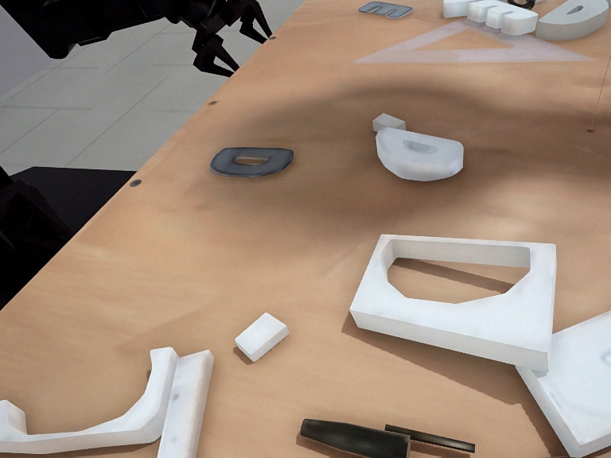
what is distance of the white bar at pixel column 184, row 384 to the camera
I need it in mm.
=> 217mm.
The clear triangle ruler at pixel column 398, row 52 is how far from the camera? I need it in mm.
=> 436mm.
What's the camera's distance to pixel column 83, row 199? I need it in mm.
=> 1154mm.
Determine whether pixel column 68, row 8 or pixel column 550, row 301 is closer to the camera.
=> Pixel column 550, row 301.
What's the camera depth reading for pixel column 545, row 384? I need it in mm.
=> 174mm.
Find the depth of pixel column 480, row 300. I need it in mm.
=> 195mm.
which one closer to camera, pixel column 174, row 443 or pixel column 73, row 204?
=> Pixel column 174, row 443.
